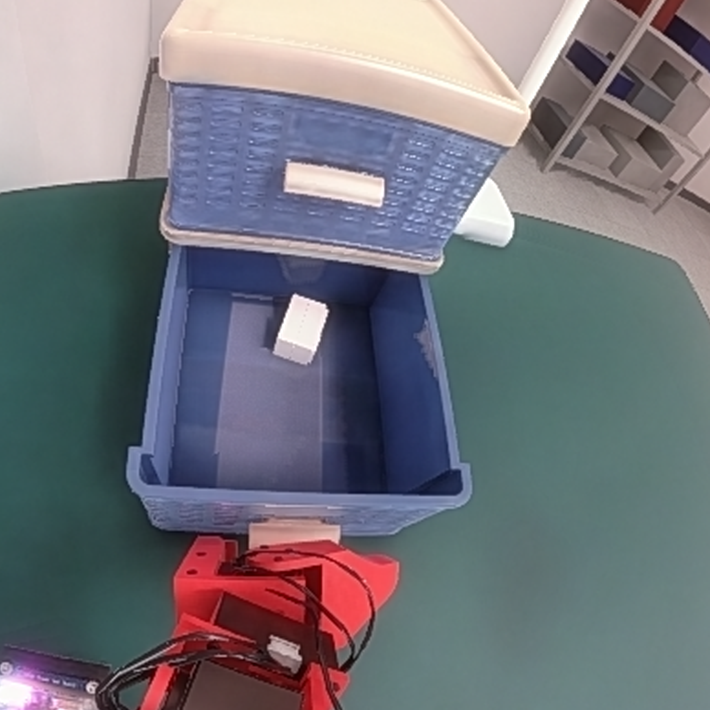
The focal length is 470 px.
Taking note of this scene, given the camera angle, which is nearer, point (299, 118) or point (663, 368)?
point (299, 118)

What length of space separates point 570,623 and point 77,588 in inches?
10.75

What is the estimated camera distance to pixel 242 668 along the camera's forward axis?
3.43 inches

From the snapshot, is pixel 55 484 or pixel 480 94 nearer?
pixel 480 94

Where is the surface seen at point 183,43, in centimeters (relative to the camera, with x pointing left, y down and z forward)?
(4.6, -9.6, 11.4)

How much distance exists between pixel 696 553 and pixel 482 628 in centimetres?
22.9

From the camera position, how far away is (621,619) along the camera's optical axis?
0.798 feet

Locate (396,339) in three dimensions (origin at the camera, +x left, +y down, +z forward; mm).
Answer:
(-21, -8, 241)

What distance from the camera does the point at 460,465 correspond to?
17.2cm

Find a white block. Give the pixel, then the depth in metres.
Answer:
(299,319), 0.246 metres

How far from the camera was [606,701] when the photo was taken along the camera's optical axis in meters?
0.211

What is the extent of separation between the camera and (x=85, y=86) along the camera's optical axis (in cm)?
60.2

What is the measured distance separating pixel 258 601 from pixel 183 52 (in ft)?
0.538

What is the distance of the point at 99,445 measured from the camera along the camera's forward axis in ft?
0.670

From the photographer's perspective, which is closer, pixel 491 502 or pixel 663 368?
pixel 491 502

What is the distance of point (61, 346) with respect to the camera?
8.81 inches

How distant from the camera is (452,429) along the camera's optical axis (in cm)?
17.9

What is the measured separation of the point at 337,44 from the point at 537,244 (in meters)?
0.315
